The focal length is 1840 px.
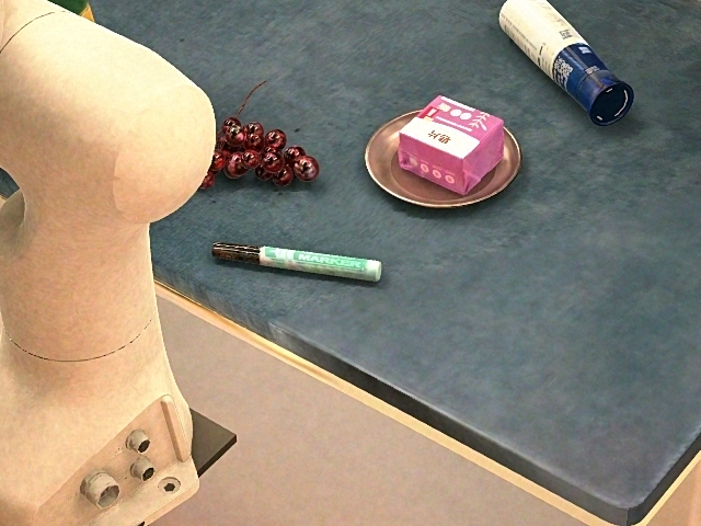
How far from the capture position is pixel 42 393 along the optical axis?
51.09 inches

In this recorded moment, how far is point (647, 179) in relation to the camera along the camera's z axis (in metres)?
1.624

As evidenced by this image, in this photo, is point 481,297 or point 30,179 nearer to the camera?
point 30,179

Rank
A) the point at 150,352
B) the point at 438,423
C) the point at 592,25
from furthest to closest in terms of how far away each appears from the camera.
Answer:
the point at 592,25 → the point at 438,423 → the point at 150,352

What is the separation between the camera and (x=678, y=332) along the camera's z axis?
148.3 cm

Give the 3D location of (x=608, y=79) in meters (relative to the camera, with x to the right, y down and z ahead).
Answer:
(0.232, -0.165, 1.659)

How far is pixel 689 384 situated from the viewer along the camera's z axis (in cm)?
144.1

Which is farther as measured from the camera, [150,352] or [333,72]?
[333,72]

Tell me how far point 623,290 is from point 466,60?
342 millimetres

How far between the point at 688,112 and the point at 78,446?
692mm

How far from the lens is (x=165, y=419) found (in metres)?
1.344

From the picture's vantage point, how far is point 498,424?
1415 mm

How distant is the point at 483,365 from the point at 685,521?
451 millimetres

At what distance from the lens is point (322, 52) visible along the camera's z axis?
1.775 meters

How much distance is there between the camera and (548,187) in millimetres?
1619

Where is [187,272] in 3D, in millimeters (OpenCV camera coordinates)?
(-137, 8, 1551)

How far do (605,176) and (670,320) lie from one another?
185 mm
